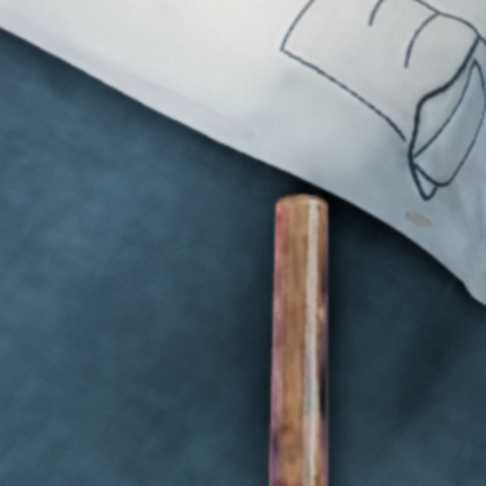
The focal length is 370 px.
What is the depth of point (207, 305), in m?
0.171
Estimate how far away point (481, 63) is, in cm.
16.7
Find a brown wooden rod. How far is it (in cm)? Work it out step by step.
Pixel: (291, 468)
Edge pixels: (270, 437), (327, 437)
Span in pixels = 327 - 270 = 57 px
Real span: about 2.3 cm
Distance = focal length * real span / span in pixels = 370 * 2.3 / 57 = 14.9 cm
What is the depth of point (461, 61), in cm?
15.9
